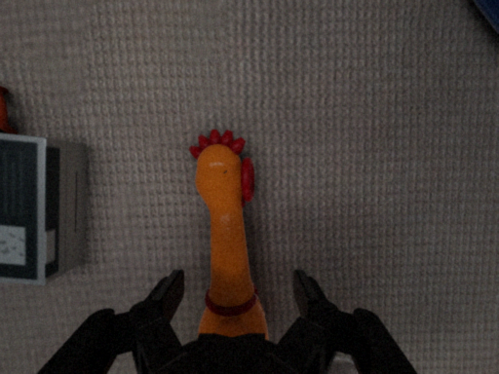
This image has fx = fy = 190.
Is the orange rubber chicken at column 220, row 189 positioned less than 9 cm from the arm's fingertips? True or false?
true
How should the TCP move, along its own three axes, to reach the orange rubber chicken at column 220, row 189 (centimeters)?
left: 1.5 cm / up: 7.0 cm / forward: 0.8 cm
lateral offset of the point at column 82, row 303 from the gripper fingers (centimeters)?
left: 17.2 cm
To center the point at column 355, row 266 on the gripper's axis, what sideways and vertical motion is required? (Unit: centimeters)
right: 12.4 cm / down: 1.9 cm
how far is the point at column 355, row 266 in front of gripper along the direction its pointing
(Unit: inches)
2.1 in
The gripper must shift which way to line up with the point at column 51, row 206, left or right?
left
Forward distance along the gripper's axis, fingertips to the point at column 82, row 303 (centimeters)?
4.6 cm
